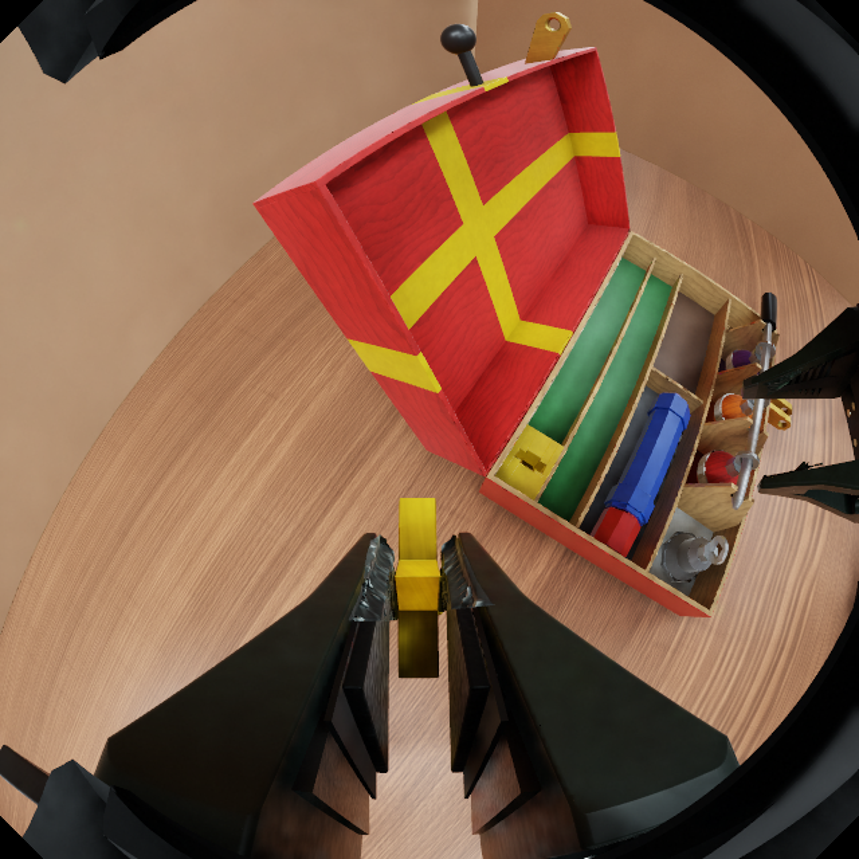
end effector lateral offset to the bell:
Right 18 cm
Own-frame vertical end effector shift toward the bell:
Down
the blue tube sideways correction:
Right 16 cm
